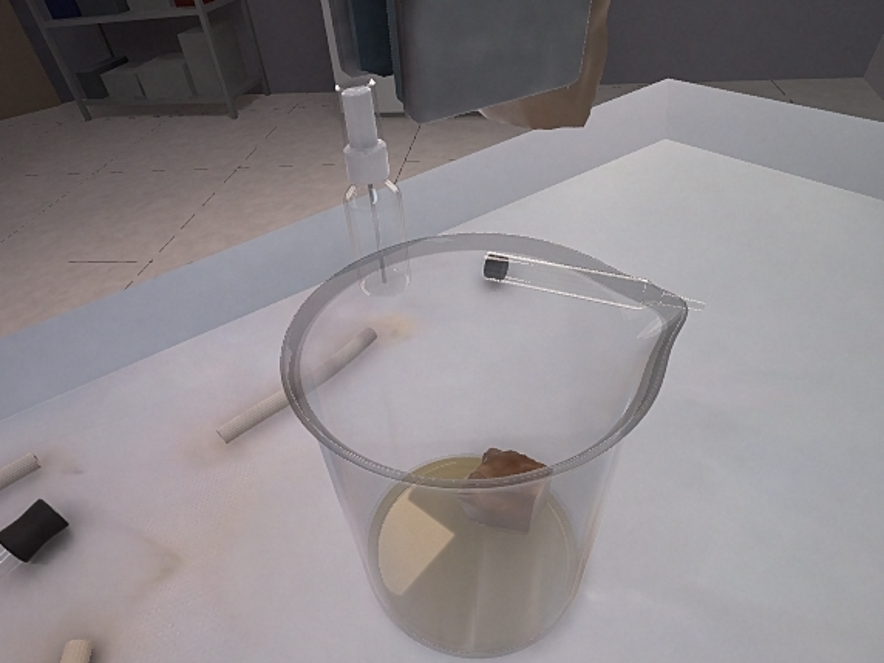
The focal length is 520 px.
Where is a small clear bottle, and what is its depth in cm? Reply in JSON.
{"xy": [376, 227], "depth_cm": 24.9}
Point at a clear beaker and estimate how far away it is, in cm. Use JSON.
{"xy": [538, 374], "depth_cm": 15.2}
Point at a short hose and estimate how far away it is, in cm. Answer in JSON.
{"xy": [248, 422], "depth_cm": 22.0}
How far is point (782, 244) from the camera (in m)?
0.271
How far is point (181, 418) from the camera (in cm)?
23.4
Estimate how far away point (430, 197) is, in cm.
37.2
